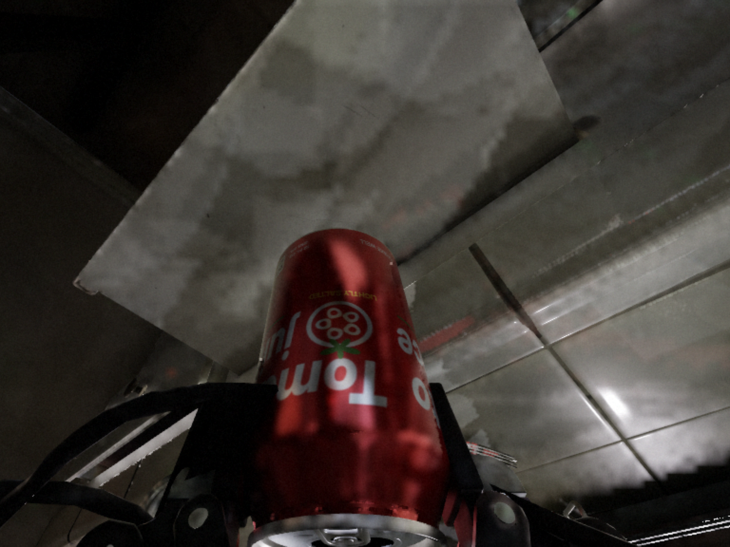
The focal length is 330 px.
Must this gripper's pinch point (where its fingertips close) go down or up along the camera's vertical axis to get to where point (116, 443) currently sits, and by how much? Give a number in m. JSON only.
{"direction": "down", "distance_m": 0.192}

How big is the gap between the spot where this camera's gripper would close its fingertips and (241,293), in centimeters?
20.3

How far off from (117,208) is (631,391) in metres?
1.20

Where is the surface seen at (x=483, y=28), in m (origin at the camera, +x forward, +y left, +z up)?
(0.204, -0.066, 0.144)

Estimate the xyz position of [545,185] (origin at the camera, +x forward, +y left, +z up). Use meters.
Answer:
(0.244, -0.119, 0.060)

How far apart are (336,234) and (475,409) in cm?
18.5

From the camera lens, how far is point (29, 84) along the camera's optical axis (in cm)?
79.8

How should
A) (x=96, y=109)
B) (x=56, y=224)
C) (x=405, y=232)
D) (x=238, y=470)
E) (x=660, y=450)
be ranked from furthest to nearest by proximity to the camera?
(x=96, y=109) > (x=56, y=224) > (x=660, y=450) > (x=405, y=232) > (x=238, y=470)

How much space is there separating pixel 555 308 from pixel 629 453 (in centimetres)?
21.6

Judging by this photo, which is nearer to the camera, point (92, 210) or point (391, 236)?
point (391, 236)

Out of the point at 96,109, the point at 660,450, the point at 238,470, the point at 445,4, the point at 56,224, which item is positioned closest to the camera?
the point at 238,470

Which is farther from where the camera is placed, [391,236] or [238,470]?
[391,236]

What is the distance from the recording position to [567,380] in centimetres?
24.3

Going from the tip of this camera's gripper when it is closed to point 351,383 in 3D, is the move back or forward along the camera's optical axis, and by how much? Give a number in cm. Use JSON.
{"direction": "back", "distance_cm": 3.6}

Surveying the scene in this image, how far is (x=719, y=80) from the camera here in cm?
21.0

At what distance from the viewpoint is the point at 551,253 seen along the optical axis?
0.633ft

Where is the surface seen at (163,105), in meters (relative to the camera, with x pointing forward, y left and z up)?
(0.879, 0.599, 0.491)

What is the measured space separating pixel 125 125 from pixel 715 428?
4.244 ft

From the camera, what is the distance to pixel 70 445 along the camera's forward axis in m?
0.07

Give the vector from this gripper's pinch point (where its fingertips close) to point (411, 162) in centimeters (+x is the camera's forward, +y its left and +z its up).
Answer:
(11.7, -4.1, 12.6)

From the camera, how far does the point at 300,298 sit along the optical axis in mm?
122

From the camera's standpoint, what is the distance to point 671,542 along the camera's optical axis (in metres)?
0.30

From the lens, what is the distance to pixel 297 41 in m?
0.19

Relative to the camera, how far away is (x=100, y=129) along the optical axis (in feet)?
2.92

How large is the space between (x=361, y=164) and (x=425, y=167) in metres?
0.05

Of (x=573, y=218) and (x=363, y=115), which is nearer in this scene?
(x=573, y=218)

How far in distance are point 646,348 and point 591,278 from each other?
85 millimetres
